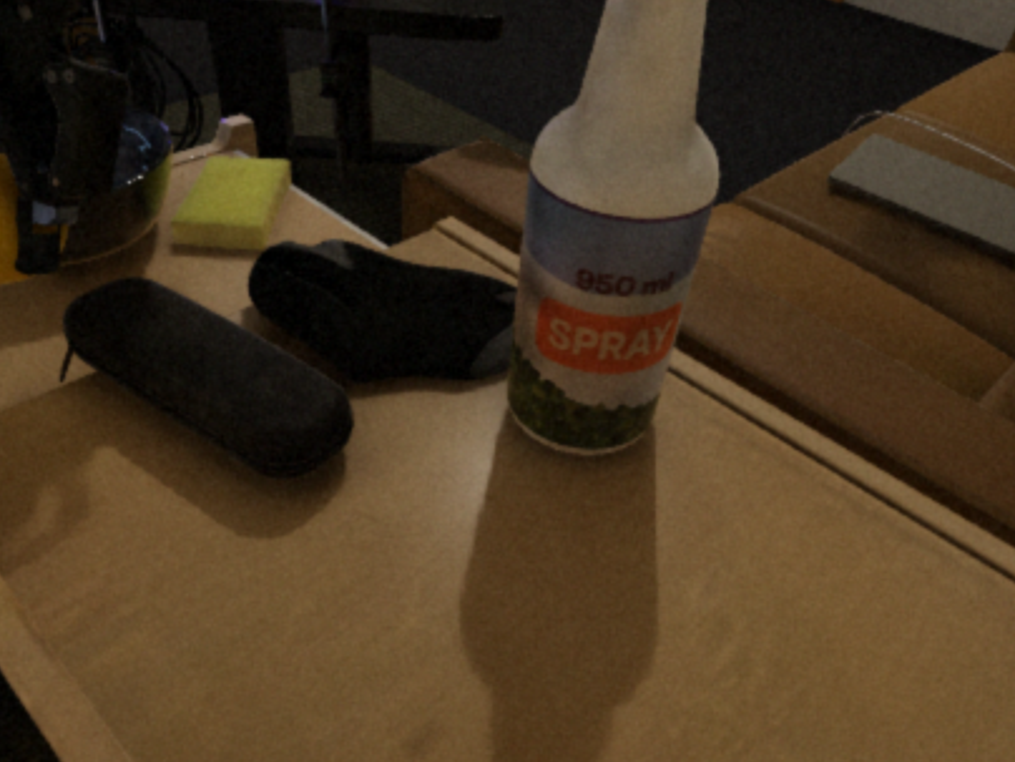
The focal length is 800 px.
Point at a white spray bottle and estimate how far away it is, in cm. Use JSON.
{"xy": [624, 290], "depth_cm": 35.8}
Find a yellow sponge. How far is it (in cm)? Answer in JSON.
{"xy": [227, 202], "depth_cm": 62.5}
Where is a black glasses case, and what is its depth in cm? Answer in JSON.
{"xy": [204, 355], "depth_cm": 41.1}
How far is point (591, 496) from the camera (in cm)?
41.6
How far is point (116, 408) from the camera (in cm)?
43.5
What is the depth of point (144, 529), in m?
0.38
